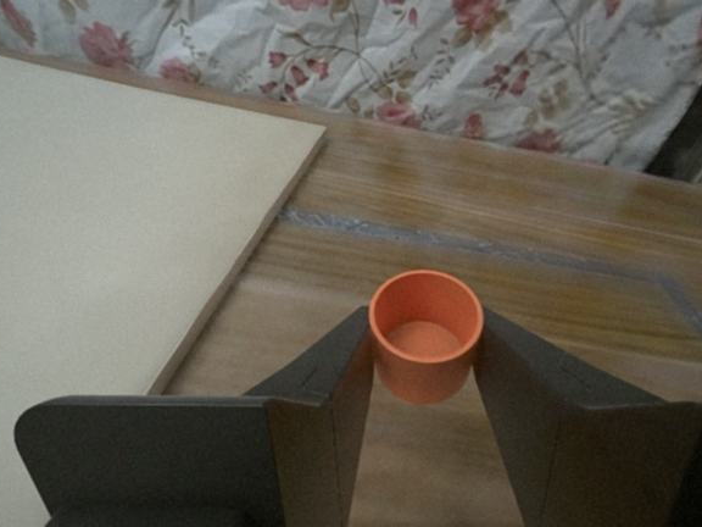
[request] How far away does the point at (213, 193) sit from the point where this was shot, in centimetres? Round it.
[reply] 29 cm.
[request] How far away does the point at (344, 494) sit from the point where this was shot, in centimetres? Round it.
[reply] 7 cm.
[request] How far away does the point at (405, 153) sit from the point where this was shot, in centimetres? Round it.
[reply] 43 cm.
